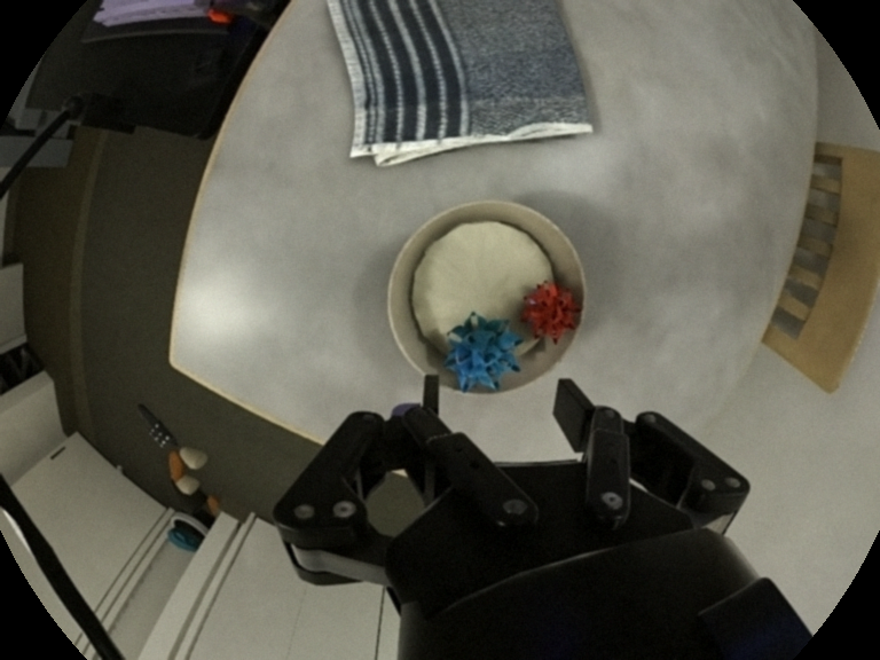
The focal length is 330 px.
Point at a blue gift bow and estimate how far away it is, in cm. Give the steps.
Position in the image: (479, 359)
Edges: (458, 373), (509, 331)
Apparent size = √((509 − 458)² + (373 − 331)²) = 66 px
True size ≈ 5.1 cm
Depth = focal length × true size / apparent size = 330 × 5.1 / 66 = 25.5 cm
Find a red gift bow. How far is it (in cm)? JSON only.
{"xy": [554, 301], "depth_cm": 24.0}
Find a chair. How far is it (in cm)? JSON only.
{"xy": [816, 351], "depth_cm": 25.6}
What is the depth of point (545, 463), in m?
0.097
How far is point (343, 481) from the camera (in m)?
0.079
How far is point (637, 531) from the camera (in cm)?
6.2
